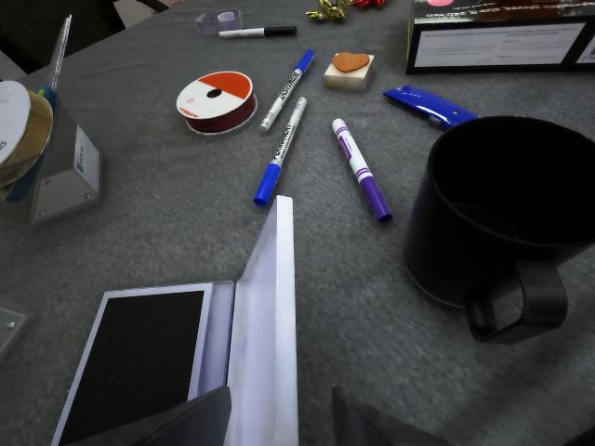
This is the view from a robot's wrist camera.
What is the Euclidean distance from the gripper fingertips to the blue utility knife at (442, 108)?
My estimate: 31.4 cm.

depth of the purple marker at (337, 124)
I'd estimate 30.7 cm.

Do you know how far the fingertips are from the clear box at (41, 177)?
It's 29.8 cm.

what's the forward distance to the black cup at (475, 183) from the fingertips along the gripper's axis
11.6 cm or so.

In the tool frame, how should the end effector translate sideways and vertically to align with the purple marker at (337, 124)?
It's 5.0 cm right and 9.1 cm up in the gripper's frame.

